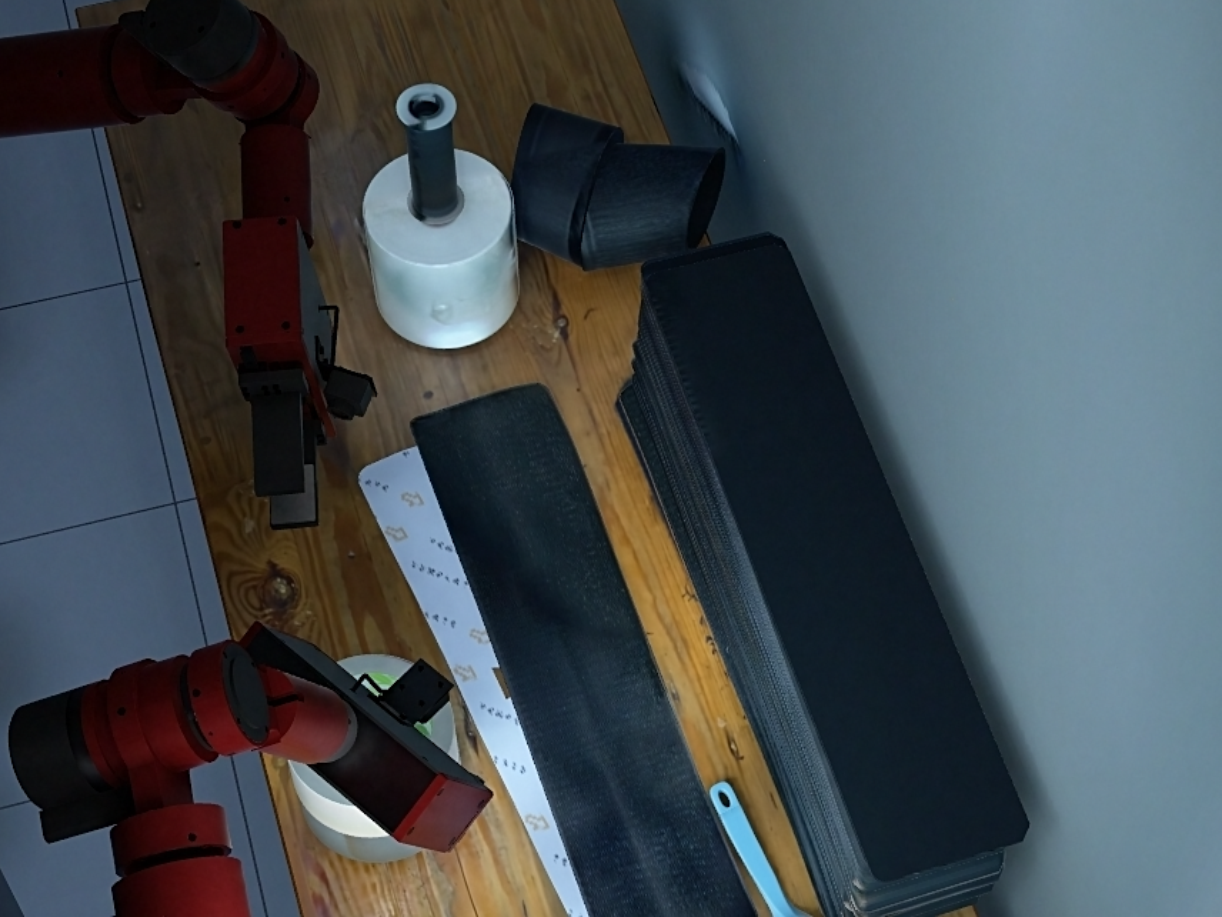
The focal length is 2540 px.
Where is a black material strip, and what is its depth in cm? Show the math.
Position in the image: (553, 653)
Edges: (509, 696), (649, 642)
Size in the image = sqrt((649 - 509)**2 + (696 - 642)**2) = 150 px
Real size ~ 10.1 cm
Distance from the camera = focal length * real size / size in the image = 2540 * 10.1 / 150 = 171.0 cm
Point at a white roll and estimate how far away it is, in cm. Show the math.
Position in the image: (454, 274)
Edges: (369, 256), (516, 243)
Size in the image = sqrt((516 - 369)**2 + (256 - 243)**2) = 148 px
Real size ~ 10.3 cm
Distance from the camera = focal length * real size / size in the image = 2540 * 10.3 / 148 = 176.8 cm
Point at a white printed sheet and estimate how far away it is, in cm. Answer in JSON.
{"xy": [416, 529], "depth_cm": 176.3}
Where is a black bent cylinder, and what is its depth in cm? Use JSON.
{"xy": [680, 186], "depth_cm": 184.0}
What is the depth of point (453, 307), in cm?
180.4
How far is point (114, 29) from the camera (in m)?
1.604
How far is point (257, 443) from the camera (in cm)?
149.7
